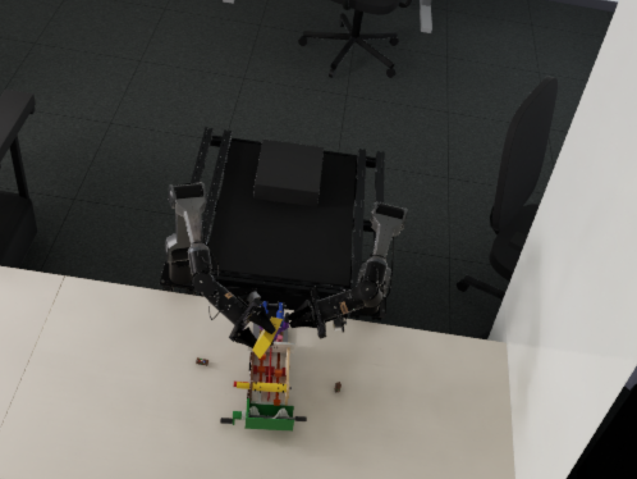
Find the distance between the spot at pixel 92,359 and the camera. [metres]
Around 2.4 metres.
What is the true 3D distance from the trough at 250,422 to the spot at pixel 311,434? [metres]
Roughly 0.2 metres in a straight line.
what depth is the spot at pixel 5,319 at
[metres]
Somewhere near 2.4 metres.
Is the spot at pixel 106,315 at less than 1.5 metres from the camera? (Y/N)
N
